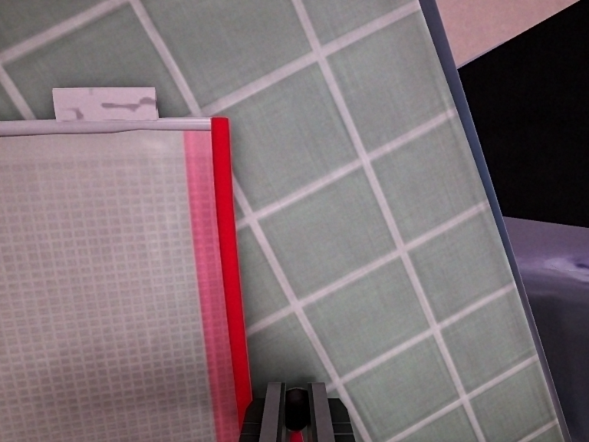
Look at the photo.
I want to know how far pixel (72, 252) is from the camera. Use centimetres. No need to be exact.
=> around 9 cm
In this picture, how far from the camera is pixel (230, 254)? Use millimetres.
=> around 95 mm
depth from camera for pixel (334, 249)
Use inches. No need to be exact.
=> around 4 in
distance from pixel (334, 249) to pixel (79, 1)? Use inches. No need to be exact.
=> around 5 in
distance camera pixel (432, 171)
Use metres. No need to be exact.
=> around 0.11 m
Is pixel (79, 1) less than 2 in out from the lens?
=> no
